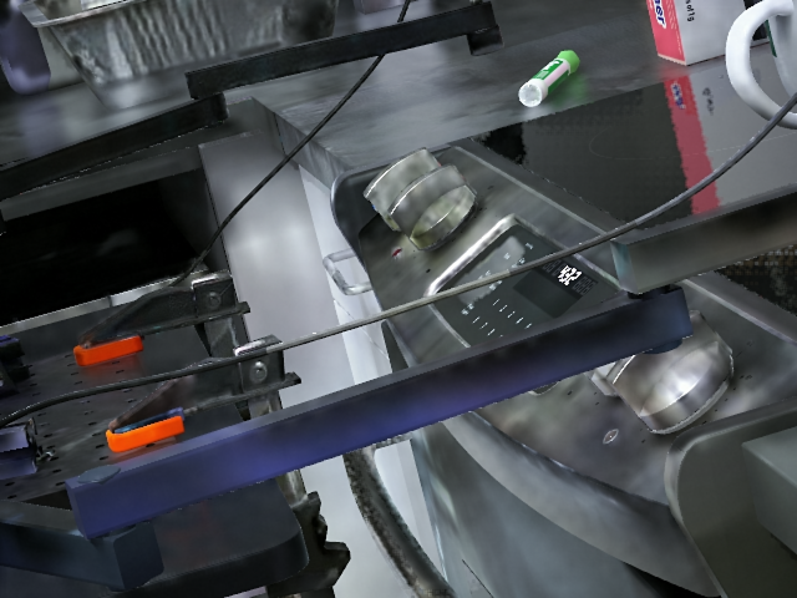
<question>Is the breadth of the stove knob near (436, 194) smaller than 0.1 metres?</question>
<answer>Yep</answer>
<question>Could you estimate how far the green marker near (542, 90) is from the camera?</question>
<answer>1.93 metres</answer>
